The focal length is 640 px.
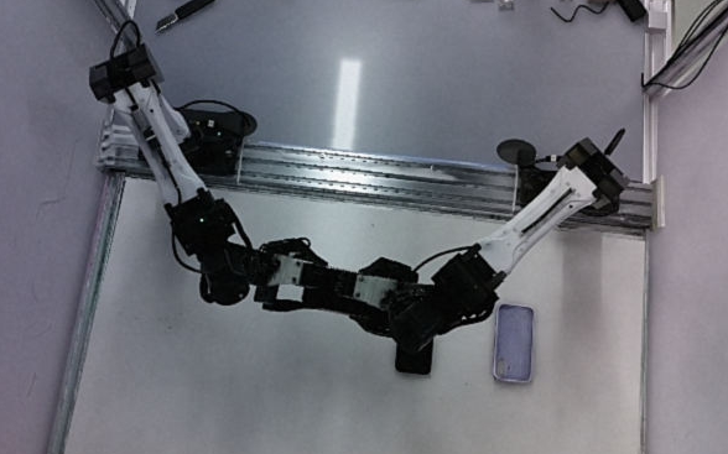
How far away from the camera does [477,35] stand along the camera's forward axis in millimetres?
1448

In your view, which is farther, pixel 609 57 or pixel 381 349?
pixel 609 57

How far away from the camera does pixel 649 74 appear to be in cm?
143.6

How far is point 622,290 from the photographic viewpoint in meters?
1.329

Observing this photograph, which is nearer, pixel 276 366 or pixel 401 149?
pixel 276 366

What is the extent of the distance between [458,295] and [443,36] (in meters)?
0.750

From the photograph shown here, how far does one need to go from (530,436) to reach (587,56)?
0.825 meters

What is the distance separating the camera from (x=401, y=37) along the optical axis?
1445mm

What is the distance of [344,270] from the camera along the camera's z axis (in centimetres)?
109.9

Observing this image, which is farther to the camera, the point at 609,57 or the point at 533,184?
the point at 609,57

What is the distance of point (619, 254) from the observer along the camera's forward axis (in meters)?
1.346

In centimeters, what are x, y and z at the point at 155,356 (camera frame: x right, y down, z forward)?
(-41.8, 26.0, 128.6)

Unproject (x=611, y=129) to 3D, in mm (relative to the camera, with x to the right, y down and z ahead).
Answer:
(533, -211, 1401)

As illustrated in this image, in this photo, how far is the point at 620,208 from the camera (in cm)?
135.3

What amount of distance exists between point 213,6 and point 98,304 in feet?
2.315

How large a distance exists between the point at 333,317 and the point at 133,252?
0.439m

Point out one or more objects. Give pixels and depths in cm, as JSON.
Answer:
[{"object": "utility knife", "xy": [165, 21], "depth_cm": 143.8}, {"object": "purple phone case", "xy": [514, 351], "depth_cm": 129.4}]

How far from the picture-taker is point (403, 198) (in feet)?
4.461
